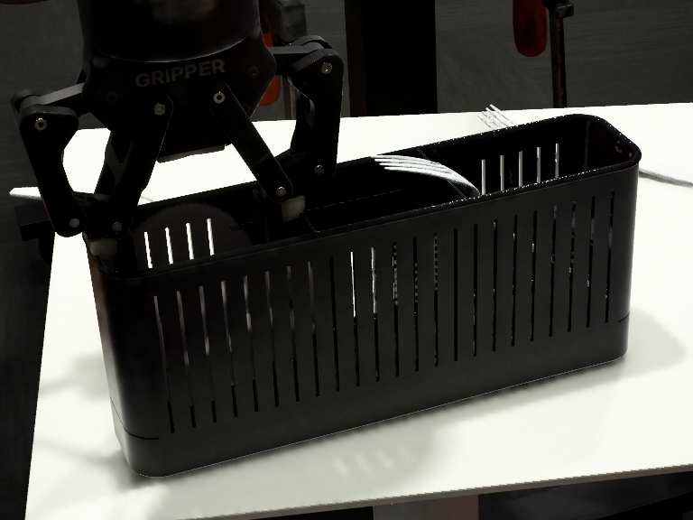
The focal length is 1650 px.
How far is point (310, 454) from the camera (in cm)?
77.0
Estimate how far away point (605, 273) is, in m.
0.793
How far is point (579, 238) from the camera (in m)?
0.777
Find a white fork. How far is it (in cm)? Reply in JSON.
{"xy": [404, 165], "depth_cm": 75.8}
